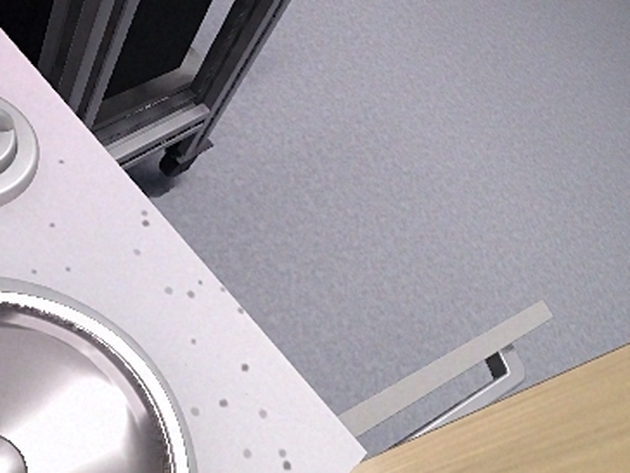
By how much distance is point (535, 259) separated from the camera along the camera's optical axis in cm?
127.9

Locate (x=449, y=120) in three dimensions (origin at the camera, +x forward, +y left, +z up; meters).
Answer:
(1.375, -0.283, 0.246)

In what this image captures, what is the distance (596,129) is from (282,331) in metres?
1.155

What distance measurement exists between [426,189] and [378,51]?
351mm

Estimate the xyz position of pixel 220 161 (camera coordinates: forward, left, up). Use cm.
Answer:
(100.9, 14.7, 11.7)

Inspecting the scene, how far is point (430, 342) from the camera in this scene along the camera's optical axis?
1038 mm

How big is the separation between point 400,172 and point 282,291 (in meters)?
0.389

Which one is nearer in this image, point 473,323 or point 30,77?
point 30,77

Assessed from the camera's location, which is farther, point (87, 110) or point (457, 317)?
point (457, 317)

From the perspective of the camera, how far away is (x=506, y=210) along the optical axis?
1.312 m

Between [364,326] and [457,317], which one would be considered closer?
[364,326]

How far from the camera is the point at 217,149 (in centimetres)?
101.8

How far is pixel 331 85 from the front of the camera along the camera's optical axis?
1.240 metres

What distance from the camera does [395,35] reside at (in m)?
1.441

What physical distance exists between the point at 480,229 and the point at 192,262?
1052 mm

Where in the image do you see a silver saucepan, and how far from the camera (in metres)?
[106,336], 0.167 metres

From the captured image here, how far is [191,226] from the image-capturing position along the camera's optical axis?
92.3 centimetres

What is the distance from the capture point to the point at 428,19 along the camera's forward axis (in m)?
1.548
